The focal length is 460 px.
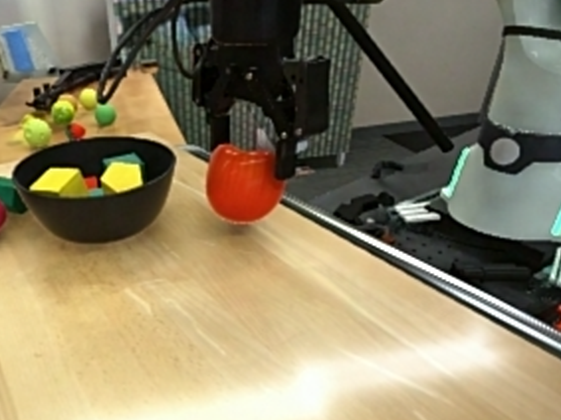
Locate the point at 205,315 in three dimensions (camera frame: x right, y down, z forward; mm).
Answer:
(-65, 86, 351)

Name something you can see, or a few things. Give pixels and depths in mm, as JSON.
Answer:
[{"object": "red apple", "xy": [234, 177], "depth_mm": 418}]

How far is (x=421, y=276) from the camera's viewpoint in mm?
475

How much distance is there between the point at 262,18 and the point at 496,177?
1.482 ft

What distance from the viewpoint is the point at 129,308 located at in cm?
34.9

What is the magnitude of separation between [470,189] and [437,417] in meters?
0.488

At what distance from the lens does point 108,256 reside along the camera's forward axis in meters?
0.411

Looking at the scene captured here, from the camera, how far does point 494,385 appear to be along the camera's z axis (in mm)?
324

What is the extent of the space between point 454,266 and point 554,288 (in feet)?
0.349

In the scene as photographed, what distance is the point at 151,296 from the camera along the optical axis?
1.198 ft

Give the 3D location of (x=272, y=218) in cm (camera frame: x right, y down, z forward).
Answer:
(-1.9, 1.3, 50.2)

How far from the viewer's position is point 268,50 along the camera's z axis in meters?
0.384

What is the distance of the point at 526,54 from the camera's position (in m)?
0.643

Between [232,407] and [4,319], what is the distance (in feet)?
0.649

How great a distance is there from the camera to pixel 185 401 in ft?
0.904
